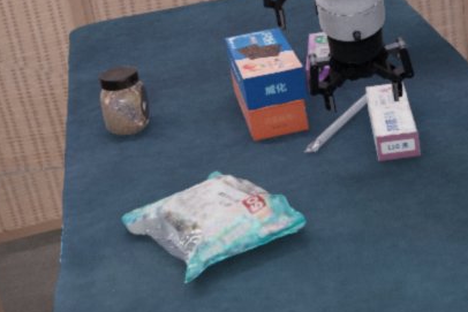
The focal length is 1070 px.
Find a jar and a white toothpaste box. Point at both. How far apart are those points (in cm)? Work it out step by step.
Jar: at (129, 116), depth ≈ 175.7 cm
White toothpaste box: at (393, 127), depth ≈ 154.9 cm
Gap across the image ≈ 40.7 cm
Depth gap = 175.7 − 154.9 = 20.8 cm
Distance = √(gap across the image² + depth gap²) = √(40.7² + 20.8²) = 45.7 cm
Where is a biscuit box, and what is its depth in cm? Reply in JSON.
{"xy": [295, 118], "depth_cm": 167.7}
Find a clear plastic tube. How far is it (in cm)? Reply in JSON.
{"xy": [345, 115], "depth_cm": 168.4}
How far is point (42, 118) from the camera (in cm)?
293.0
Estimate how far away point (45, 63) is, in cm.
288.1
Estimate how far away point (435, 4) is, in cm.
289.2
